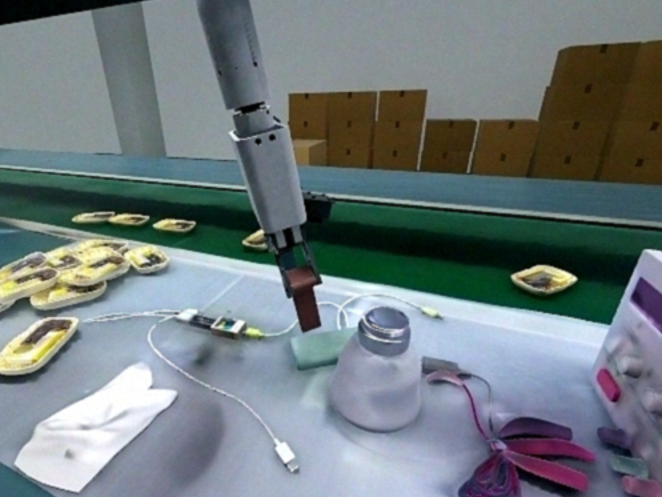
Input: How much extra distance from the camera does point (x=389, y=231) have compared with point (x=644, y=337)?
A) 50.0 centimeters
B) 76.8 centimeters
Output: A)
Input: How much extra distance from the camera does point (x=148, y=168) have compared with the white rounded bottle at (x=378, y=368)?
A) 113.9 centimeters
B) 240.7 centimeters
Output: A)
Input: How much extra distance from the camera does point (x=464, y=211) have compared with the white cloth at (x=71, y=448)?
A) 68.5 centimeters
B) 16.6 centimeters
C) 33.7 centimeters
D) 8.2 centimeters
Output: A)
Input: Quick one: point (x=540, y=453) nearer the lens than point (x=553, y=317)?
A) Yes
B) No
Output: A)
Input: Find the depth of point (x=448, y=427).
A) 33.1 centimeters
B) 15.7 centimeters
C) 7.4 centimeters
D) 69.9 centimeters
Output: A)
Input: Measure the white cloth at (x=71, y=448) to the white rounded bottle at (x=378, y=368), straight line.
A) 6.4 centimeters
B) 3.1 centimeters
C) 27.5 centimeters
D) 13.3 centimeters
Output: C)
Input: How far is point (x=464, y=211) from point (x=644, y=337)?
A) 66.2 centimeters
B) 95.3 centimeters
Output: A)
